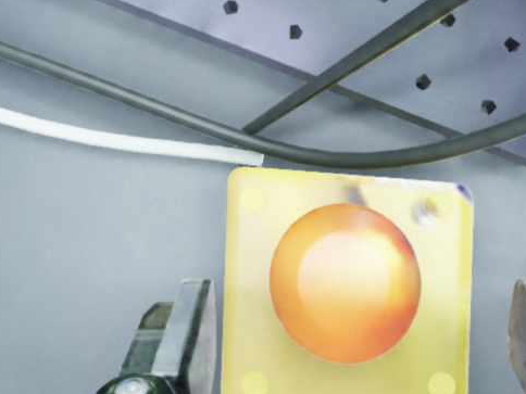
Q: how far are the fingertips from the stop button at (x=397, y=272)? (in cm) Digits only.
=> 1.1
